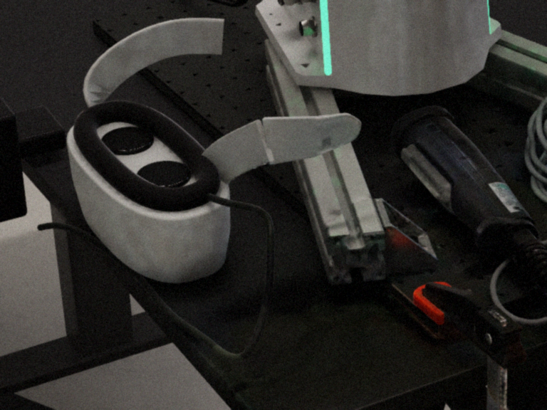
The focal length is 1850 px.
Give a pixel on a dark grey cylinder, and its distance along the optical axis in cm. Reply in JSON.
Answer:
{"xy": [461, 188], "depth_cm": 134.4}

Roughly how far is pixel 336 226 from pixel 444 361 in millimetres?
127

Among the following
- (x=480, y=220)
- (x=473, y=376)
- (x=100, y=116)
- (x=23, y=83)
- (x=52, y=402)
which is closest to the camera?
(x=473, y=376)

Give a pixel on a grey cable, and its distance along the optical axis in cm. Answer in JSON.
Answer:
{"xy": [529, 146], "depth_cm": 140.8}

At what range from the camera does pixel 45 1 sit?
70.33 inches

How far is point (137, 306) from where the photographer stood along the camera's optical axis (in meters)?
2.568

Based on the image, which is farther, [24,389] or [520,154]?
[24,389]

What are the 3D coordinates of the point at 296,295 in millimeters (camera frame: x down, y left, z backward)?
(64, -16, -1313)

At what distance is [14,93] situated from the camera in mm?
1616

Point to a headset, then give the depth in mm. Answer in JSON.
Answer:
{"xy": [134, 186], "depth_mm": 1305}

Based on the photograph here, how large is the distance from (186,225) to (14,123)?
0.792 ft

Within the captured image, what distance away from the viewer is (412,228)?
1336 mm

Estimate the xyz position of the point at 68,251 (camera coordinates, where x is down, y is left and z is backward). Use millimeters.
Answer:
(60, 262, -2364)

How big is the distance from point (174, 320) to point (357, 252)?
0.136 metres

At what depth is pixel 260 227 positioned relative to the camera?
1.398m

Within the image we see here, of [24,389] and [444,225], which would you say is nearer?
[444,225]

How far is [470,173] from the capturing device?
1.352m

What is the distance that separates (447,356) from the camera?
1.239 meters

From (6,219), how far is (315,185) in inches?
11.72

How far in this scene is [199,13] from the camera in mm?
1715
